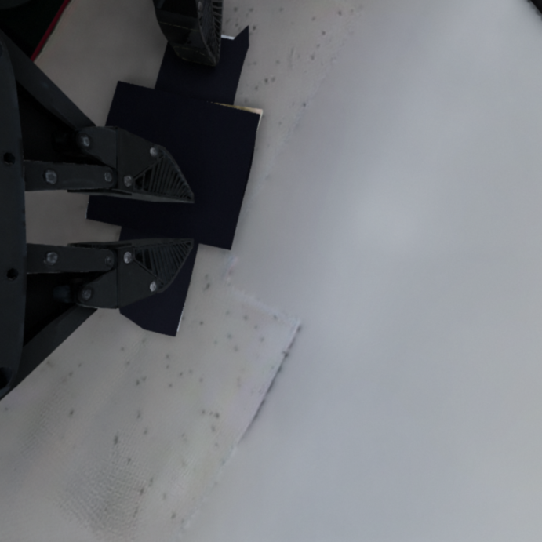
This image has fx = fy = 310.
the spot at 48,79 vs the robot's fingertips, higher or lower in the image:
higher
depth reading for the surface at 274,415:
21.9 cm
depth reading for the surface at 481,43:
23.8 cm
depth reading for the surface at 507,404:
22.3 cm
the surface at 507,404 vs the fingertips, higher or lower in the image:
lower
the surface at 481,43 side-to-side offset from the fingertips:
21.0 cm to the right
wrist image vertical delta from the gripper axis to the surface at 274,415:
13.2 cm down
